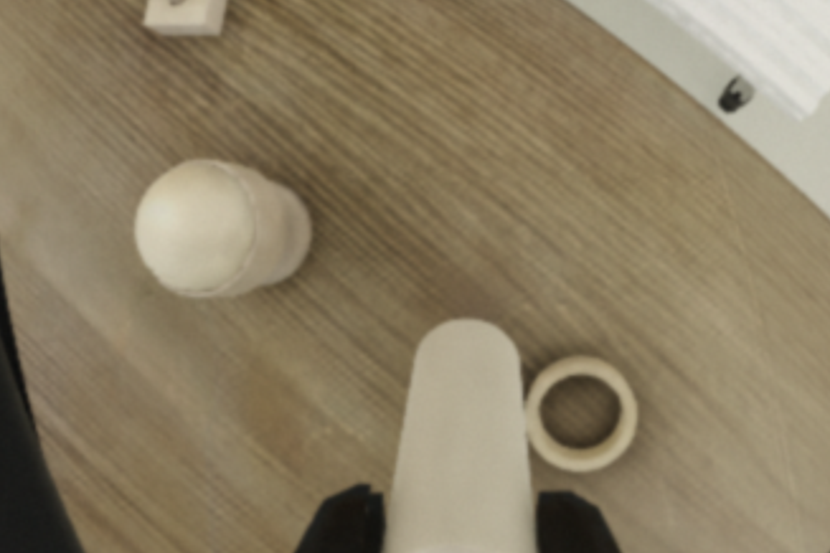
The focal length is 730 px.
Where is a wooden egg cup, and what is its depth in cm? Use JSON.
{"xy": [272, 216], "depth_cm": 23.7}
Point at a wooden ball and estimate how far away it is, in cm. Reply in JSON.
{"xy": [191, 204], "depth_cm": 21.0}
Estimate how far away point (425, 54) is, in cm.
26.9
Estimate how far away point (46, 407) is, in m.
0.312
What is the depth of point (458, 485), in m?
0.133
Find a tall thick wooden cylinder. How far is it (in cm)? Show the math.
Location: (465, 399)
Endpoints: (393, 488), (529, 488)
Apparent span = 529 − 393 = 136 px
Actual span ≈ 2.7 cm
Depth = focal length × actual span / apparent span = 730 × 2.7 / 136 = 14.5 cm
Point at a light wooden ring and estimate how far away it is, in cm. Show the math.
Location: (585, 462)
Endpoints: (581, 355), (581, 471)
Apparent span = 471 − 355 = 116 px
Actual span ≈ 4.3 cm
Depth = focal length × actual span / apparent span = 730 × 4.3 / 116 = 27.1 cm
